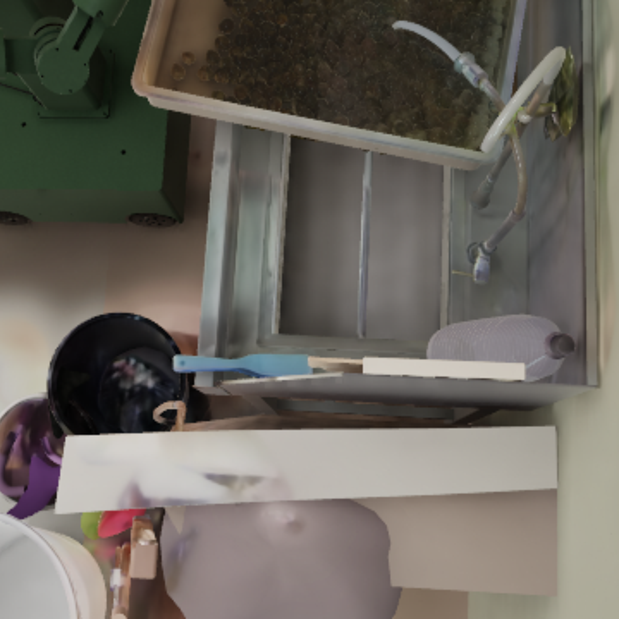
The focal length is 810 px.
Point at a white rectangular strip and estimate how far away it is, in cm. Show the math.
Pixel: (463, 367)
Edges: (308, 361), (524, 372)
Size in pixels = sqrt((524 - 308)^2 + (372 - 361)^2) = 216 px
True size: about 27.0 cm
Distance = focal length * true size / size in pixels = 810 * 27.0 / 216 = 101.2 cm
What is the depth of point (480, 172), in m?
1.422
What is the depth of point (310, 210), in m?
1.593
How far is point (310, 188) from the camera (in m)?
1.602
